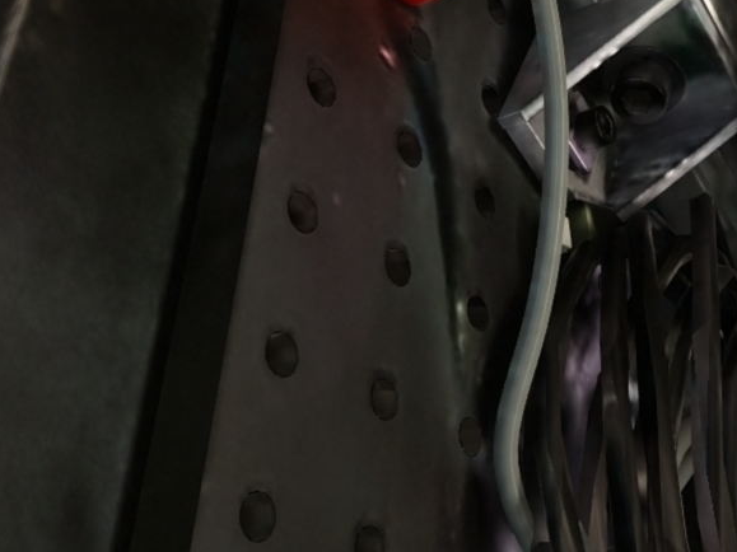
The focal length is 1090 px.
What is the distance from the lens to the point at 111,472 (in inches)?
6.47

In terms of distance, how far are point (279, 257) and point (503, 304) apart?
0.213 feet

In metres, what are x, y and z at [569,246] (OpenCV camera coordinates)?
(0.045, -0.007, 0.243)

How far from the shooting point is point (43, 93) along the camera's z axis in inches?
6.60

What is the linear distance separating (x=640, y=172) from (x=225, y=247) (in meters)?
0.121

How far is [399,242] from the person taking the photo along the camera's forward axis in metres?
0.205

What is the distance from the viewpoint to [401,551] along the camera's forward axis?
0.620 ft

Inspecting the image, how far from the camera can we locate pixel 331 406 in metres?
0.183

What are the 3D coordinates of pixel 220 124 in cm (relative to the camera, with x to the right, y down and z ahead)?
(-2.5, -2.7, 19.0)

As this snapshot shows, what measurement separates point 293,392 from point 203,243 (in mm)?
28

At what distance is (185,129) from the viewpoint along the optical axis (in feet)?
0.616

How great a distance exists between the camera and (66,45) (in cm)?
17.2

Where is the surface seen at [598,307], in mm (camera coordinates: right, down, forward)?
(55, 7, 259)

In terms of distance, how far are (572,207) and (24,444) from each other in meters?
0.134

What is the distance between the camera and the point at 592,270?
0.237 metres

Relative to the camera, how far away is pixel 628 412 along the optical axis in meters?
0.208

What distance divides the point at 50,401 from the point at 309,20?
8.2 cm

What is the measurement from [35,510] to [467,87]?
0.416 feet
